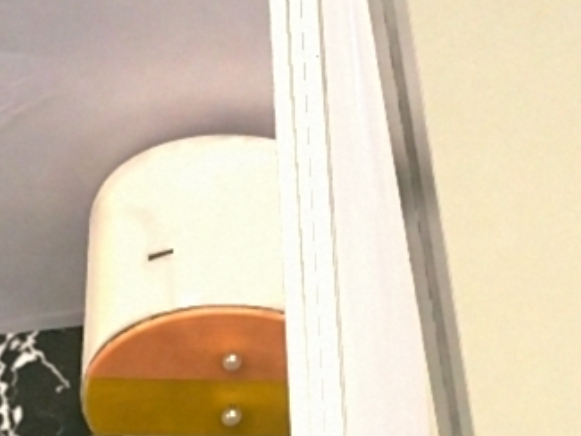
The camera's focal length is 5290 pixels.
Camera-to-point 265,356 range in m? Answer in a sentence.
The range from the camera to point 265,356 is 4.00 m.
How far from point 308,297 is point 324,197 in m? Answer in a sentence.
The estimated distance from point 308,297 to point 324,197 is 0.07 m.
nearer the camera? point 308,297 or point 147,331
Answer in a sentence.
In this photo, of point 308,297 and point 147,331, the one closer to the camera is point 308,297.
I want to know how far point 303,274 is from the camera. Measure in m. Answer in a sentence.
Point 303,274 has a depth from the camera of 3.11 m.
Report the depth value at point 179,206. Measure in m. Answer in a sentence.
The depth at point 179,206 is 4.04 m.
